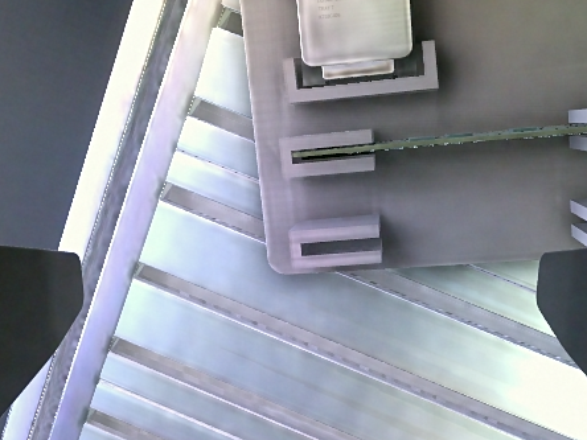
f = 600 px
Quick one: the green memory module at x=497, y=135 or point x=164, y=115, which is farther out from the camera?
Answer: Point x=164, y=115 is the more distant one.
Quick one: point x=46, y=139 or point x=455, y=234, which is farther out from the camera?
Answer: Point x=46, y=139 is the more distant one.
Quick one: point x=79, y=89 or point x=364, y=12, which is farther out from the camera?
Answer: Point x=79, y=89 is the more distant one.
